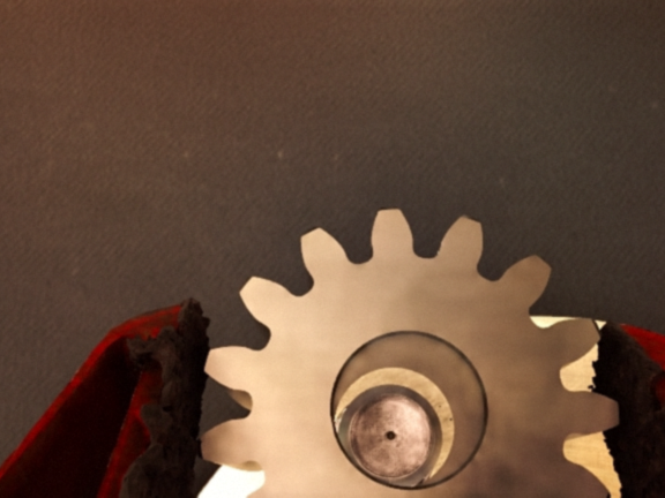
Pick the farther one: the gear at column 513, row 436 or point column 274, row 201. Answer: point column 274, row 201
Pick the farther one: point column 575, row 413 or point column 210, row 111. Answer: point column 210, row 111
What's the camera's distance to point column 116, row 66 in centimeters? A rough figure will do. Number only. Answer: 18
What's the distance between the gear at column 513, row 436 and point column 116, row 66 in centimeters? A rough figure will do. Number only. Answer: 12
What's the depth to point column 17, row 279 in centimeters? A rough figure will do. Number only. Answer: 16
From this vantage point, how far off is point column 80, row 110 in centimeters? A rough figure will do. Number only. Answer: 17
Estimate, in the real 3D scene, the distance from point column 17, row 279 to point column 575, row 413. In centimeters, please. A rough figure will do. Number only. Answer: 11
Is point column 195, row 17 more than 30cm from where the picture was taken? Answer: nope
